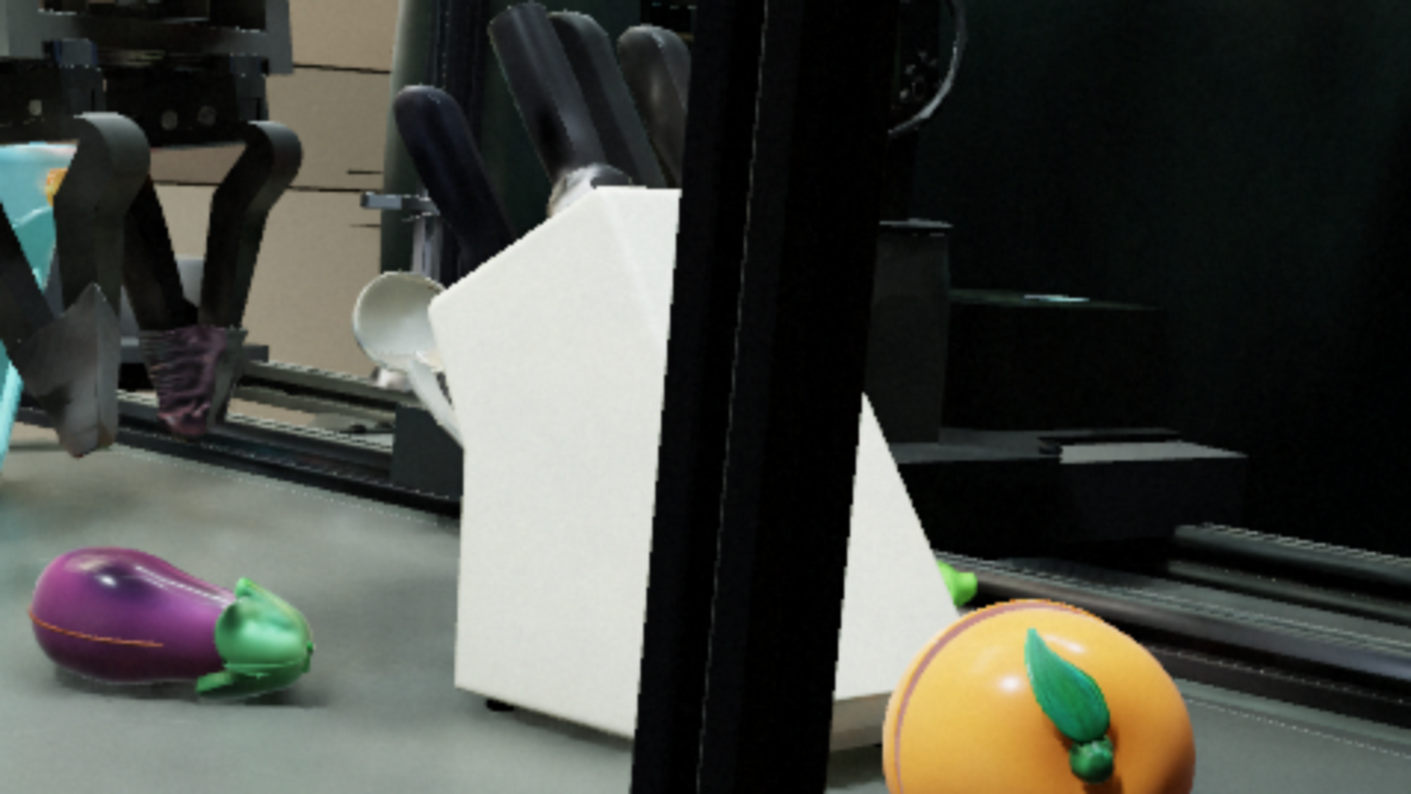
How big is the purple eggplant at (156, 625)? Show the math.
Real size ≈ 7.2 cm
Edges: (32, 594), (311, 664)
Size in pixels = sqrt((311 - 32)^2 + (664 - 594)^2) = 288 px
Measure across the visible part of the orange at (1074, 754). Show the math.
Real size ≈ 5.6 cm
Edges: (901, 754), (1195, 754)
Size in pixels = 1195 - 901 = 294 px
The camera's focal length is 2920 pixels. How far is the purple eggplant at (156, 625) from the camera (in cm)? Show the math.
Distance from the camera = focal length * real size / size in pixels = 2920 * 7.2 / 288 = 73.0 cm
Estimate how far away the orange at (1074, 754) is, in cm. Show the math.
Distance from the camera = focal length * real size / size in pixels = 2920 * 5.6 / 294 = 55.6 cm
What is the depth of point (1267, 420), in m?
1.047
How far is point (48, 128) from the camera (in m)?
0.660
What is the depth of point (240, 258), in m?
0.741
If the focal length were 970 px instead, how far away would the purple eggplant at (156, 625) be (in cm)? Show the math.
Distance from the camera = focal length * real size / size in pixels = 970 * 7.2 / 288 = 24.2 cm
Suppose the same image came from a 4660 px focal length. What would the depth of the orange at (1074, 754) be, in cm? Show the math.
Distance from the camera = focal length * real size / size in pixels = 4660 * 5.6 / 294 = 88.8 cm
